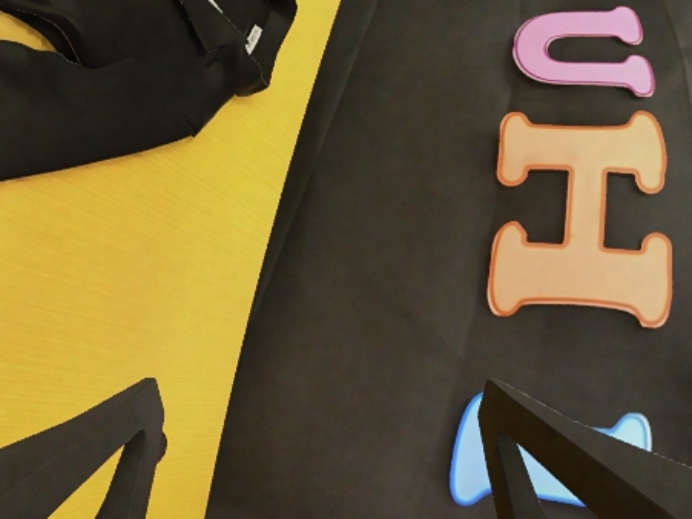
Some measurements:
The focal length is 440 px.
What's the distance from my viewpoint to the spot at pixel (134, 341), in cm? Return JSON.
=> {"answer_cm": 48.9}
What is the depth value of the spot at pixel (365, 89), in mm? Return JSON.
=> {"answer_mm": 910}
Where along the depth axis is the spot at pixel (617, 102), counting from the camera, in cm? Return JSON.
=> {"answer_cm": 67.4}
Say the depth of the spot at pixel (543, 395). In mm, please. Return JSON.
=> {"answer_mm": 585}
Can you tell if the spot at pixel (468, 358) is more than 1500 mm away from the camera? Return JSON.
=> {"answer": false}
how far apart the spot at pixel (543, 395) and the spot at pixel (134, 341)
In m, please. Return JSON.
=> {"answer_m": 0.563}
